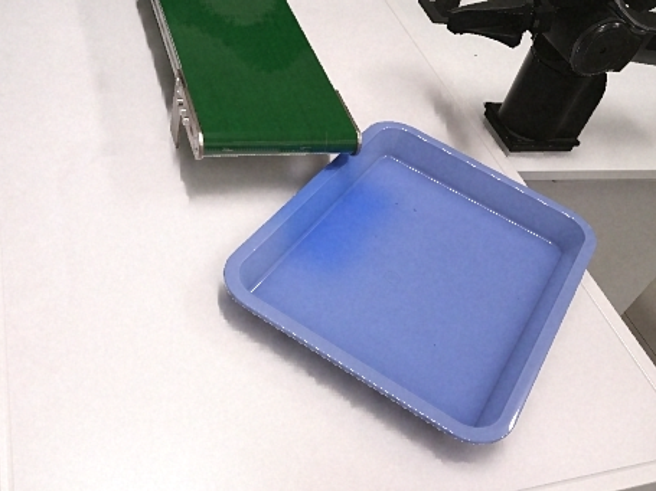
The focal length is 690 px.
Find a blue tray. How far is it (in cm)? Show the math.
Position in the image: (388, 265)
Endpoints: (285, 204), (551, 344)
Size in pixels = √((551 - 285)² + (344 - 204)²) = 301 px
Physical size ≈ 25.2 cm
Distance from the camera = focal length · physical size / size in pixels = 690 · 25.2 / 301 = 57.8 cm
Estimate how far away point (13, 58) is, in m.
0.71
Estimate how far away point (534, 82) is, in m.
0.74
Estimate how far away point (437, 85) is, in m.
0.85
